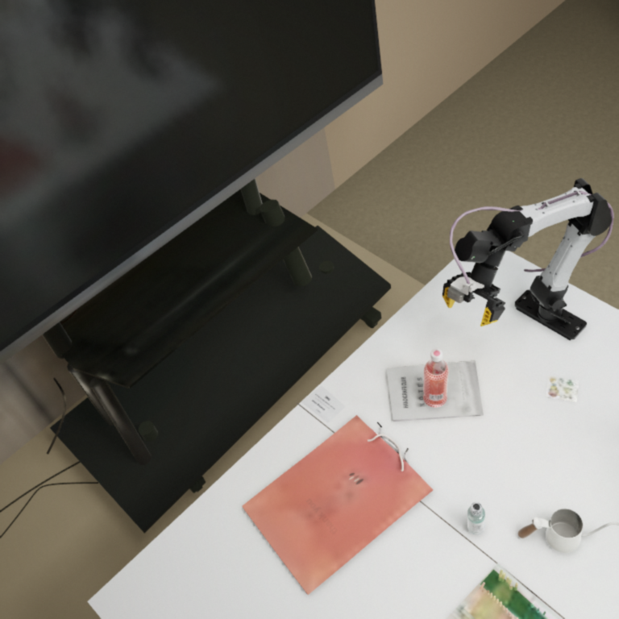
[request] Estimate depth: the flat orange rectangle @ (363, 483). I need it in meters. Format: JSON
[reply] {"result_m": 1.99}
[request] please estimate depth for the gooseneck pot @ (563, 521)
I need it in meters. Format: JSON
[reply] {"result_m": 1.86}
[request] Estimate the real-world distance between the flat orange rectangle @ (363, 483) and the sticker sheet @ (560, 384). I need it in meters. Format: JSON
[reply] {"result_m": 0.59}
[request] For this image, determine the depth of the flat grey rectangle @ (413, 378). I need it in meters. Format: JSON
[reply] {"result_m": 2.17}
[request] camera to the sticker sheet @ (560, 384) distance pls
I need it in meters. Format: JSON
[reply] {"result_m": 2.09}
[request] What's the distance to the pink drink bottle @ (434, 399) from the camera position? I need it in meters. Format: JSON
[reply] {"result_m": 2.06}
[request] The spot at (376, 406) is how far from the camera? I need it in meters. Format: JSON
[reply] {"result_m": 2.14}
[request] The spot at (561, 243) is how far from the camera? I need it in meters. Format: JSON
[reply] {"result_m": 2.03}
